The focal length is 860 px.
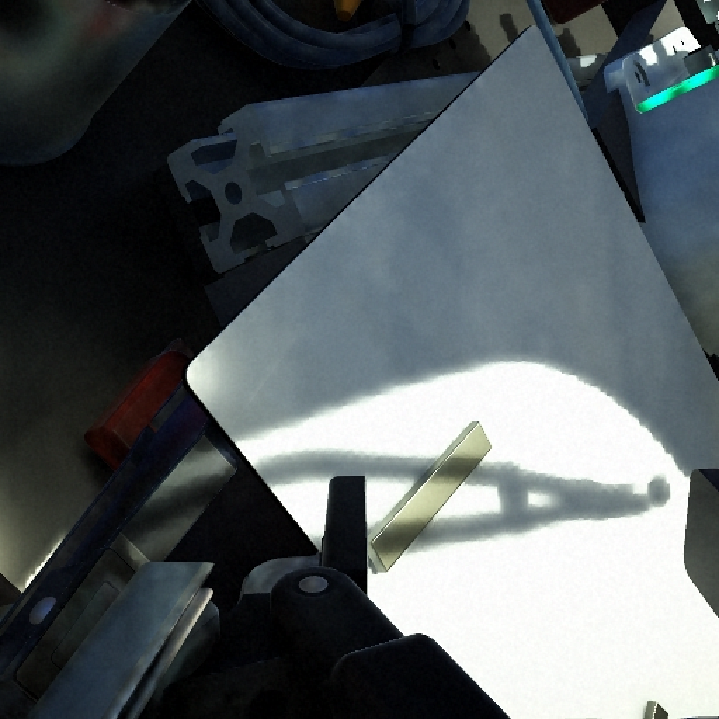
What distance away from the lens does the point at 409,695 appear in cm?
8.9

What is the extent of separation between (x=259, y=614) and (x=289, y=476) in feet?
0.280

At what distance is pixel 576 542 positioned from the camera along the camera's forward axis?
28.1 centimetres

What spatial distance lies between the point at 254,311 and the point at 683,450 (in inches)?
8.14

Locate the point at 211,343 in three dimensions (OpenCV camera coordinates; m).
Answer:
(-0.034, -0.004, 0.196)

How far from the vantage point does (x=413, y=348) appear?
24.1 cm

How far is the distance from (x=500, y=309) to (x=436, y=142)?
0.055m

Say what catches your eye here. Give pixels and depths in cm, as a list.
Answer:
- cable coil (273, 34): 30.5 cm

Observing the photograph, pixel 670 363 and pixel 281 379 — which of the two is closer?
pixel 281 379

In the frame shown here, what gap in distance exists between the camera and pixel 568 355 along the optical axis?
293 millimetres

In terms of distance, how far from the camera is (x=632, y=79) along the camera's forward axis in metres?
0.404

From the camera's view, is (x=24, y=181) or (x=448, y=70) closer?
(x=24, y=181)

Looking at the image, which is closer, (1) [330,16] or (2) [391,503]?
(2) [391,503]

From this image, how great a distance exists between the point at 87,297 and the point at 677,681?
9.61 inches

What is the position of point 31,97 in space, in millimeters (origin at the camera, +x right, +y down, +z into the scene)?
(-79, -63, 208)

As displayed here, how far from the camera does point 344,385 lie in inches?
8.73

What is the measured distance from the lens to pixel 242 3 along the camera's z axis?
29.6 cm

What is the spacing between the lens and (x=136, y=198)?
0.263 m
